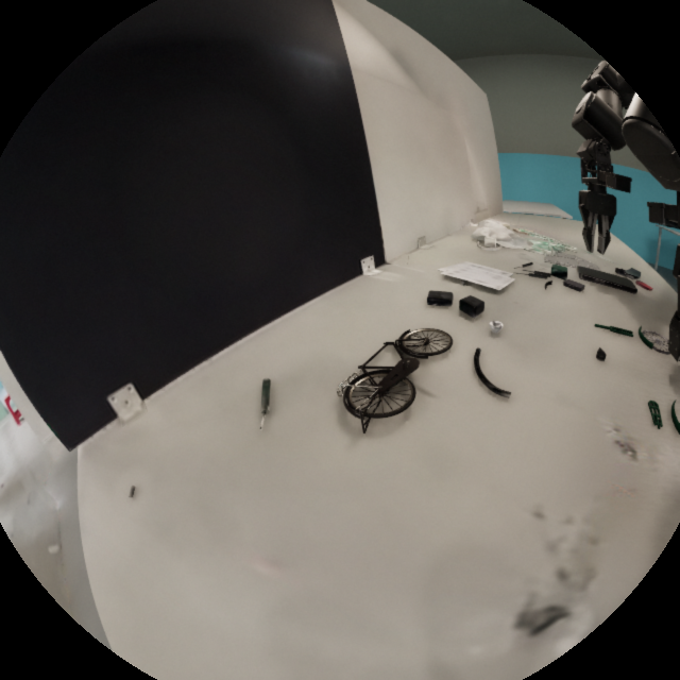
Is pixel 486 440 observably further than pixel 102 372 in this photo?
No

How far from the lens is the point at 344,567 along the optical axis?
125 millimetres

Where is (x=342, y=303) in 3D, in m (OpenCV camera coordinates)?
(0.005, -0.069, 0.494)

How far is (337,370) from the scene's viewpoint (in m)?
0.32

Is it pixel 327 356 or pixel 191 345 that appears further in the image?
pixel 191 345

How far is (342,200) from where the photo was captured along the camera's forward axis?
1.729 ft

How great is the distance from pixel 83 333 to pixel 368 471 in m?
0.39

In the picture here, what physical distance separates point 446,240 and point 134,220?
35.46 inches

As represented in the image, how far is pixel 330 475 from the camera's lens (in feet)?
0.63

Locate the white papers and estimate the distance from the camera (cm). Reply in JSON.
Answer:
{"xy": [465, 271], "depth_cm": 52.1}

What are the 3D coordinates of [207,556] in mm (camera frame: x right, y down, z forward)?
(-99, 161, 134)

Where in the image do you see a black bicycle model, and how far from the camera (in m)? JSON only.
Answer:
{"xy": [395, 371], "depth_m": 0.265}

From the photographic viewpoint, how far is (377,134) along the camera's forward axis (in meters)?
0.55

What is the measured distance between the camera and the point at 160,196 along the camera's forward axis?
0.27 m

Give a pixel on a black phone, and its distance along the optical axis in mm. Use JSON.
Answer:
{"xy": [592, 273], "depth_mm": 395}

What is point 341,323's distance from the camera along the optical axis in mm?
422

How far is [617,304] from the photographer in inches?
11.72

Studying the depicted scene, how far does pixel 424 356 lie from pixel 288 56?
62.2 centimetres

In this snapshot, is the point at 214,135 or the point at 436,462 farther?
the point at 214,135

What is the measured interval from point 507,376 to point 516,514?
0.503ft
